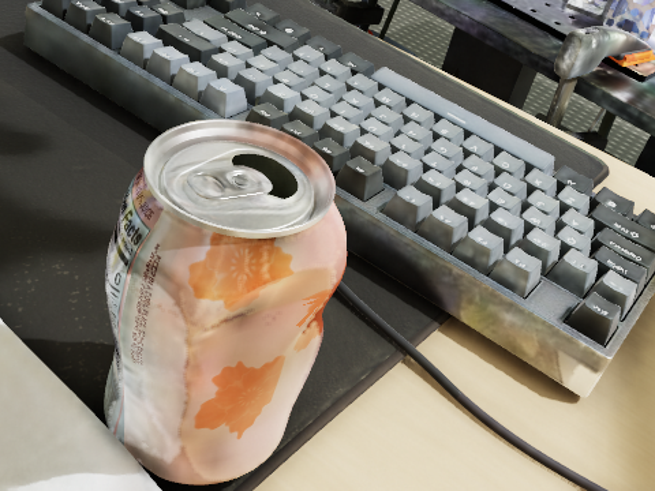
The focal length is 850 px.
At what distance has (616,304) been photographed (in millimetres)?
373

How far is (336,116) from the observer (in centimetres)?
44.2

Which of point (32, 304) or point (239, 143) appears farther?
point (32, 304)

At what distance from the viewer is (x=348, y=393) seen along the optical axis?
0.341 metres

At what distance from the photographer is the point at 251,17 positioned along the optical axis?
512mm

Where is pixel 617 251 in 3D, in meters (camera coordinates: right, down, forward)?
(0.137, 0.003, 0.405)

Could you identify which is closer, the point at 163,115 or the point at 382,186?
the point at 382,186

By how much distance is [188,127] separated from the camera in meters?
0.250

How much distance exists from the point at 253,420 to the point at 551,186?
23.1cm

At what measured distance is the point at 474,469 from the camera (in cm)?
32.9

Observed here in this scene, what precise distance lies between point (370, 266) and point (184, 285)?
0.191 m

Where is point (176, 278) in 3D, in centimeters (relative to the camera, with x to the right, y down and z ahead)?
(-3.9, 0.9, 22.1)

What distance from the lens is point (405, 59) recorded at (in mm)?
579

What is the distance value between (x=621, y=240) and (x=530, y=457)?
0.425ft

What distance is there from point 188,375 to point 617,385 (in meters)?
0.219

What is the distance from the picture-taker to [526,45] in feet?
2.313

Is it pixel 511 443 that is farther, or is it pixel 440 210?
pixel 440 210

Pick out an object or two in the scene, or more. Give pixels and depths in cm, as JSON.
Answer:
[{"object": "black cable", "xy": [446, 383], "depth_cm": 35.4}, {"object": "orange soda can", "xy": [187, 228], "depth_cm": 22.0}]
